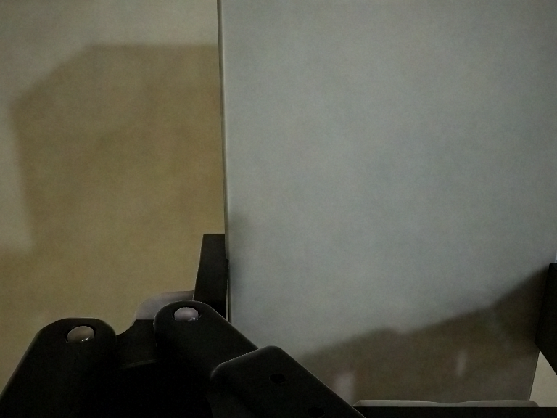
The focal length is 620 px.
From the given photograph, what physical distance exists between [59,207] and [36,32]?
0.264 feet

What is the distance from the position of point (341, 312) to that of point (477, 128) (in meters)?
0.053

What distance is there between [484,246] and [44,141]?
0.688 ft

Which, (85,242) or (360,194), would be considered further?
(85,242)

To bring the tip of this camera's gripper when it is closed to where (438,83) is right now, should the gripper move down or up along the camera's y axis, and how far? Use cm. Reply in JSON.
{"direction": "up", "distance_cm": 3.8}

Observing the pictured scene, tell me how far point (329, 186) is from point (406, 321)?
0.131ft

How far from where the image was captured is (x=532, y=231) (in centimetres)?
14.2

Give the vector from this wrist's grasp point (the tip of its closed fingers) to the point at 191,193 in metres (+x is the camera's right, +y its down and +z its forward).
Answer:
(-0.066, -0.019, 0.121)

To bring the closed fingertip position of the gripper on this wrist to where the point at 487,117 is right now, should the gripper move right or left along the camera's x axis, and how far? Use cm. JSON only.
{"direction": "right", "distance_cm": 1.9}

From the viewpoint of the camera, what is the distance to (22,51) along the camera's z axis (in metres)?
0.265

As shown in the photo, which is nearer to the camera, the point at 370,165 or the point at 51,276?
the point at 370,165

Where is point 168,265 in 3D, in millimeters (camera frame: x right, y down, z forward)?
(-55, 28, 309)

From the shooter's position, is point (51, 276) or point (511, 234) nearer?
point (511, 234)

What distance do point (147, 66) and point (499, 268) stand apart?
0.182 meters

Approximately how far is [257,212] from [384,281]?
35mm

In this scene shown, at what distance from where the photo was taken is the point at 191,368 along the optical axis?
105 mm

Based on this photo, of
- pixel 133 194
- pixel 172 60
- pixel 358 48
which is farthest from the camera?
pixel 133 194

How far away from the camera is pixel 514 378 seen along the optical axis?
158 mm

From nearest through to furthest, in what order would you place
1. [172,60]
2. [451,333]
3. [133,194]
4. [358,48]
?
[358,48], [451,333], [172,60], [133,194]

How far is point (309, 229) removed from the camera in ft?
0.461

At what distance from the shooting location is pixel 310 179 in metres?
0.136

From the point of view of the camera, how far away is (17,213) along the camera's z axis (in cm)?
29.4

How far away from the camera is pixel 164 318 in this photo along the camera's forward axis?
115 mm

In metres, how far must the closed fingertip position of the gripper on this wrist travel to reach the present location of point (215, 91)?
0.132

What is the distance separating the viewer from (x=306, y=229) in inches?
5.53

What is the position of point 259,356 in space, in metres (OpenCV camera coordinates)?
(-0.003, 0.023, 0.098)

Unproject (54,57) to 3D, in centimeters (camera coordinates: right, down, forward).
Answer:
(-9.6, -6.5, 26.7)
